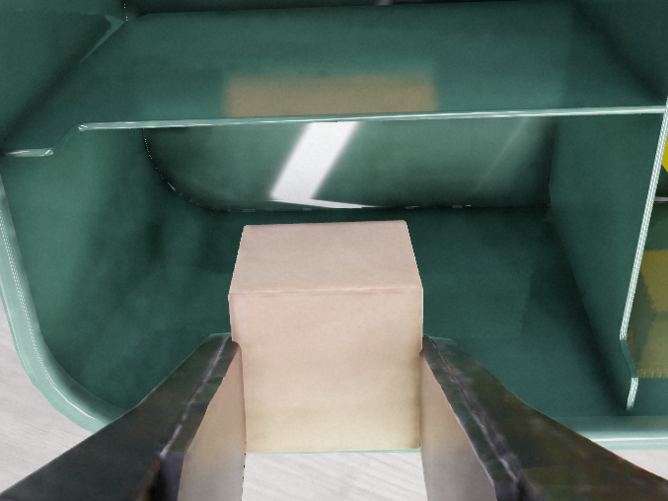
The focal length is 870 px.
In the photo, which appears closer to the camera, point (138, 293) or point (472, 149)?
point (138, 293)

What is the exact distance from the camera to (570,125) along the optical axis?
0.21m

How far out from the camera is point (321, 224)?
0.16 metres

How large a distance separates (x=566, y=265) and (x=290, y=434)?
10.3 centimetres

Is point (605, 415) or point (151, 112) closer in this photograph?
point (151, 112)

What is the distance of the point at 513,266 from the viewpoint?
218 millimetres

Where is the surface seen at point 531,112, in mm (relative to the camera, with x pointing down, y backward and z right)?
(-24, -154, 34)

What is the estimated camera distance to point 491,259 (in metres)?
0.22

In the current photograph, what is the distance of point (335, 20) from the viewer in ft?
0.66

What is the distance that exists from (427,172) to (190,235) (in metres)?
0.07

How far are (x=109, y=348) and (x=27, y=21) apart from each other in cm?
6.9

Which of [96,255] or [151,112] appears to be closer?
[151,112]

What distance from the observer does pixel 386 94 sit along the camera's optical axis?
6.35 inches

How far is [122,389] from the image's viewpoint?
0.18 meters

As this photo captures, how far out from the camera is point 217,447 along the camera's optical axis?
0.368ft

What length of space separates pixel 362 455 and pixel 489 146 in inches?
4.62

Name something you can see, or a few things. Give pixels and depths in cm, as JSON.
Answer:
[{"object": "wooden cube", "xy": [294, 318], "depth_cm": 13.4}]

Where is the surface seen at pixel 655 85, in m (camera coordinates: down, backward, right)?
(-0.029, -0.158, 0.057)
